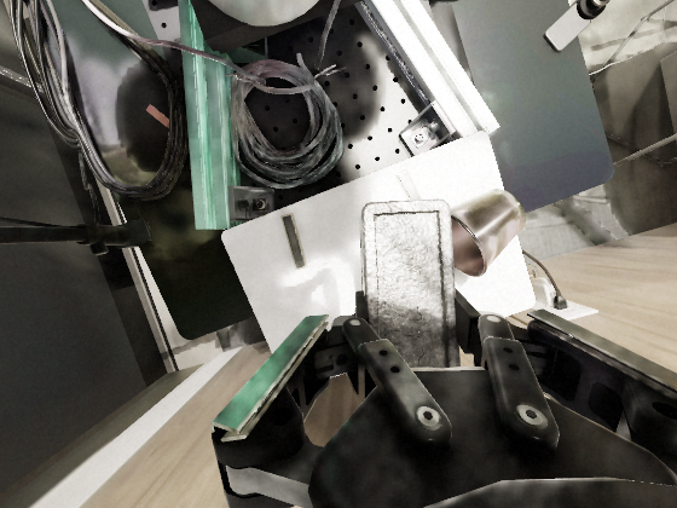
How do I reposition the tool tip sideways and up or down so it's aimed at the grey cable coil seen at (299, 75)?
Left by 9.1 cm, up by 18.3 cm
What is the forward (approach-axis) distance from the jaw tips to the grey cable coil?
18.3 cm
